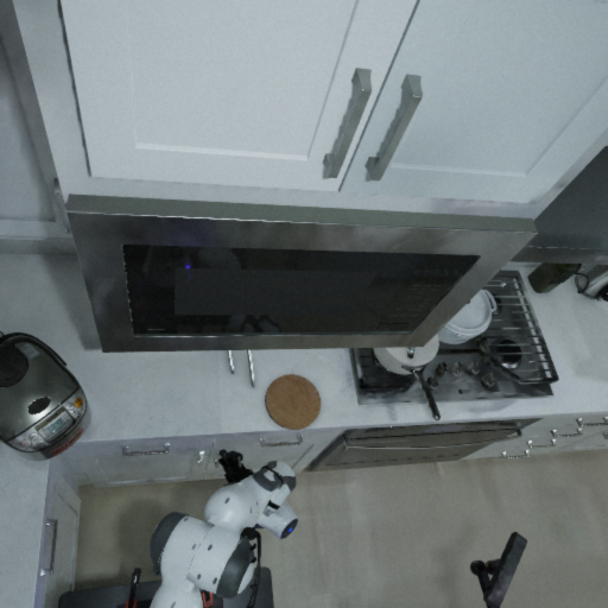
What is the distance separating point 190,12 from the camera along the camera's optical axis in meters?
0.513

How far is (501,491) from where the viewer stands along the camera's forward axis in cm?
272.3

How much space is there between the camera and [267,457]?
2.106 m

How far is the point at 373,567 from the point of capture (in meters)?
2.404

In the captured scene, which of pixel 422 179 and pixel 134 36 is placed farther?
pixel 422 179

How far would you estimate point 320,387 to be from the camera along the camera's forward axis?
1753 millimetres

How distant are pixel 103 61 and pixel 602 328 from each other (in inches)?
86.47

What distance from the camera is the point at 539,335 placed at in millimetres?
2012

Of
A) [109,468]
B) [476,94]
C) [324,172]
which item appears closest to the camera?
[476,94]

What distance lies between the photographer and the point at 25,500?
4.607 ft

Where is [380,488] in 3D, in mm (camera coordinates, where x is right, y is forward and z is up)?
(378, 2588, -911)

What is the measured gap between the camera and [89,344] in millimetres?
1649

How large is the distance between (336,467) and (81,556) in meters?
1.130

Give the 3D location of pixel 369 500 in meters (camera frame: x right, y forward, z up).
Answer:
(0.320, 2.548, -0.955)

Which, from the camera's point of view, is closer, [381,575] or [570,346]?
[570,346]

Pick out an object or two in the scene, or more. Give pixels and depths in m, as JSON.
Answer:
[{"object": "round cork trivet", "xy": [291, 391], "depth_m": 1.715}, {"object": "oven door", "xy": [469, 441], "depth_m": 2.199}, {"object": "microwave door", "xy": [190, 278], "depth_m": 0.907}]

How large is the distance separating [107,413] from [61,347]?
0.264 meters

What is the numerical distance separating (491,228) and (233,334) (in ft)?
1.834
